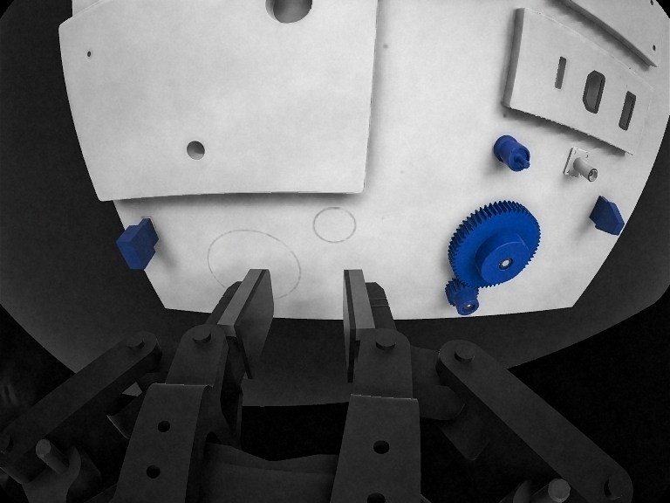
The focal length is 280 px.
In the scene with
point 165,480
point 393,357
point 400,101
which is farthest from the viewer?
point 400,101

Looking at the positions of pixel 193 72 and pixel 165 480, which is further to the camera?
pixel 193 72

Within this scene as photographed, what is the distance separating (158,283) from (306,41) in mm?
190

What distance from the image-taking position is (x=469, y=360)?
5.5cm

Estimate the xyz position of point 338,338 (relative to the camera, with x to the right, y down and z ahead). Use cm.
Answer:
(0.3, 7.5, 23.6)

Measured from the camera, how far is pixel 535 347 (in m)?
0.27

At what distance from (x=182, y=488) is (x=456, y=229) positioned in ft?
0.53

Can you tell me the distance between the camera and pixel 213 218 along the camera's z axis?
148 mm

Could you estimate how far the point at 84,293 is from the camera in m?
0.21

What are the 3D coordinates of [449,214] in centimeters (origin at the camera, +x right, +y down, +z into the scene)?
(6.4, -2.1, 14.6)

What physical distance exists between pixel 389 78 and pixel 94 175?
15.9cm

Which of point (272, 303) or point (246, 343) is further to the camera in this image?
point (272, 303)

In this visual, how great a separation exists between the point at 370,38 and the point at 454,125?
0.06m

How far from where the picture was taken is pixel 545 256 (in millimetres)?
166

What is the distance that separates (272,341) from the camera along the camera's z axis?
24.1 cm

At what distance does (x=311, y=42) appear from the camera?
0.269 ft

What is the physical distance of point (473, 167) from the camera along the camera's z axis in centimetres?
12.7

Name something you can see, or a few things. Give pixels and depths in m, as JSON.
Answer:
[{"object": "small blue block", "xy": [606, 219], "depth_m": 0.124}]
